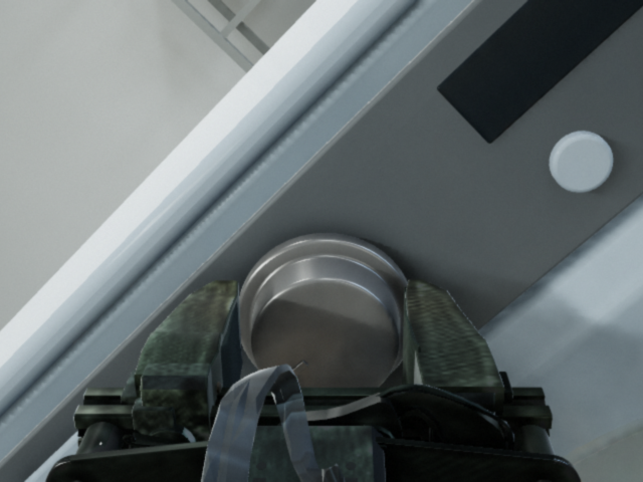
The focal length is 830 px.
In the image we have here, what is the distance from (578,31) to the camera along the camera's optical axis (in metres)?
0.200

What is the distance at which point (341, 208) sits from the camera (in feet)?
0.724

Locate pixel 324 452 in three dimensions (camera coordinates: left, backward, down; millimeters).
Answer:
(0, -152, 39)

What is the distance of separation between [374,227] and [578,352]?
0.064 meters

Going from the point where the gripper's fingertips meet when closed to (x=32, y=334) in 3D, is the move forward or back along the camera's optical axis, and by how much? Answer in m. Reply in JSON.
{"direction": "forward", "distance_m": 0.022}

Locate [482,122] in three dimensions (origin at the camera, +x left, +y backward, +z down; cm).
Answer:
(-4.1, -21.0, -3.0)

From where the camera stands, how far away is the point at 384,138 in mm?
213

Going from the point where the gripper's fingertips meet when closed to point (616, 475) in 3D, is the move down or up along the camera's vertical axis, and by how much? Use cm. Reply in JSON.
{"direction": "down", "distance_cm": 8.2}

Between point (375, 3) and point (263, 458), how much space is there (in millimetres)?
112

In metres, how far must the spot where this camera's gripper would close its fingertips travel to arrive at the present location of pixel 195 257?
0.041

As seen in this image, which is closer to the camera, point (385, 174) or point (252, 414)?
point (252, 414)

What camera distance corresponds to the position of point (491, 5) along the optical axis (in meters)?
0.200

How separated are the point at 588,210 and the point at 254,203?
89 mm

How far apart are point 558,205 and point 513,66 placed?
0.040 metres

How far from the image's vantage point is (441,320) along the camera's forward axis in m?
0.192

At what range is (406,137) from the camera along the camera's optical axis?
0.698 feet

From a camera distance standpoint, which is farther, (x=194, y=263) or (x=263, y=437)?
(x=194, y=263)

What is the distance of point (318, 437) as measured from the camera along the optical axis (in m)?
0.156

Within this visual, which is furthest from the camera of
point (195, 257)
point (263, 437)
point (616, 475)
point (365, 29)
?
point (616, 475)

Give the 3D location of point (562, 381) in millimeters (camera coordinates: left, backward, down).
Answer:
(-65, -222, 38)

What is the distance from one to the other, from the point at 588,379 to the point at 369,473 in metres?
0.099

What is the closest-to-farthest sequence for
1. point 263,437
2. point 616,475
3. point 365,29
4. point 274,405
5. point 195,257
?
point 263,437
point 274,405
point 365,29
point 195,257
point 616,475

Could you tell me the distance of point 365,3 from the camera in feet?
0.662

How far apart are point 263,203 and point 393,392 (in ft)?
0.262

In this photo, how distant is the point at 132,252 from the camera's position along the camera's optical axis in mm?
228

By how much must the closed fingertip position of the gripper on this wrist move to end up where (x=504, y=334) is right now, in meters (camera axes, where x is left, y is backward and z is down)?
(-0.052, -0.014, 0.005)

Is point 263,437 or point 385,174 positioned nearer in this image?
point 263,437
